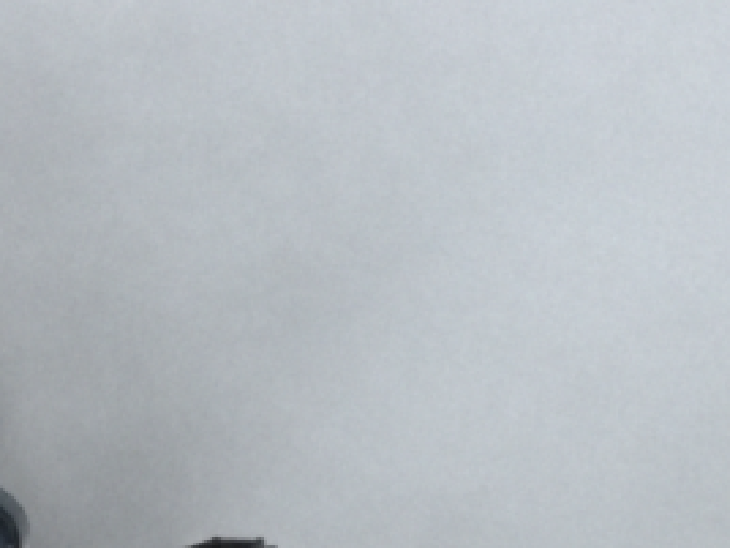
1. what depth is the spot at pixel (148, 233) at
0.559m
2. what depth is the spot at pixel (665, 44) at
0.513m
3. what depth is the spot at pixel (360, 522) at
0.523m
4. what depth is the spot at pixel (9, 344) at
0.570m
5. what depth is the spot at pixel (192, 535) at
0.540m
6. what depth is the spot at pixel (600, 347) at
0.506m
